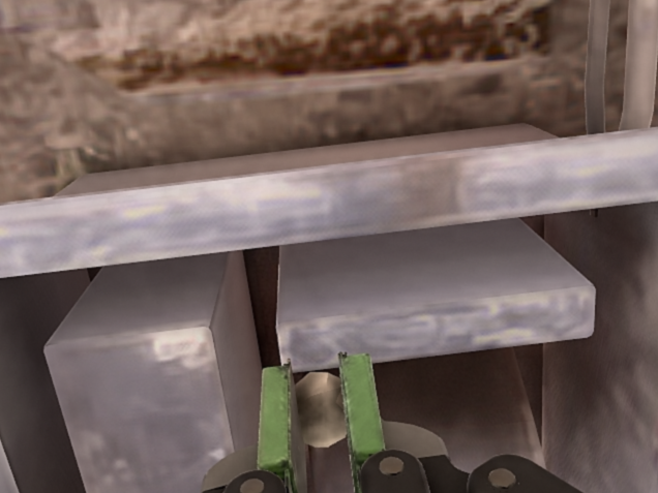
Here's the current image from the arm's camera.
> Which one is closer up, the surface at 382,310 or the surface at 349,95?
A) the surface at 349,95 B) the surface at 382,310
B
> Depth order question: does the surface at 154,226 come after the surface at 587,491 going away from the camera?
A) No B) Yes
A
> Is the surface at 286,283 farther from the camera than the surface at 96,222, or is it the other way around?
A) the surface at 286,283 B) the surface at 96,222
A
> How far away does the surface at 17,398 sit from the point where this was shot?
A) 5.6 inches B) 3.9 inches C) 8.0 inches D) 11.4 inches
C
